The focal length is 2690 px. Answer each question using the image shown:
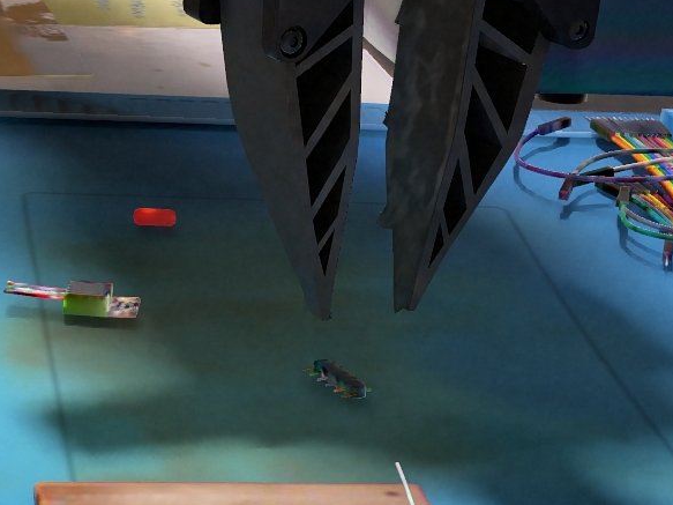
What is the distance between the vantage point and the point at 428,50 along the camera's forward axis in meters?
0.523

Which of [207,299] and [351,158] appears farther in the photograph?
[207,299]

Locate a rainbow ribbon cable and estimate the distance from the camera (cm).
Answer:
(659, 133), 72.7 cm

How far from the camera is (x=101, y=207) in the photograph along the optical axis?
25.37 inches

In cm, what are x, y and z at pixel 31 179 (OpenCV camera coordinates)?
(-7.5, -1.8, 66.1)

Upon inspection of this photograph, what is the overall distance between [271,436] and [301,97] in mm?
66

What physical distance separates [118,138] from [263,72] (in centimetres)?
20.8

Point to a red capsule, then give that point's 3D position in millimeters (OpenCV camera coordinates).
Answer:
[169,214], at (-39, -9, 630)

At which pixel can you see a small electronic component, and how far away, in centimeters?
[80,291], 56.7 centimeters

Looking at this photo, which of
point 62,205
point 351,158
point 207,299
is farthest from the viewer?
point 62,205

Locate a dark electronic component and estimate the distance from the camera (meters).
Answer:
(351,387), 0.536 meters

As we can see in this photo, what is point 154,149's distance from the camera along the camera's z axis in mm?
694

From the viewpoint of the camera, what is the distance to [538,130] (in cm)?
72.0

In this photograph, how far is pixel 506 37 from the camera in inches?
20.30

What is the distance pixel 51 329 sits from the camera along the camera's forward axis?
0.563m

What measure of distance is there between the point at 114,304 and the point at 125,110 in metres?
0.163

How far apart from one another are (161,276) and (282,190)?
0.095 meters

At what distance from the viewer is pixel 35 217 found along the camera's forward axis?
2.076 feet

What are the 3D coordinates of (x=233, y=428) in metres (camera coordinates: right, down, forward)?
(-0.020, 0.034, 0.520)

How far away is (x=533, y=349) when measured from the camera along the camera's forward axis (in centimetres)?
57.6

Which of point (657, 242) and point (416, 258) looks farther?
point (657, 242)
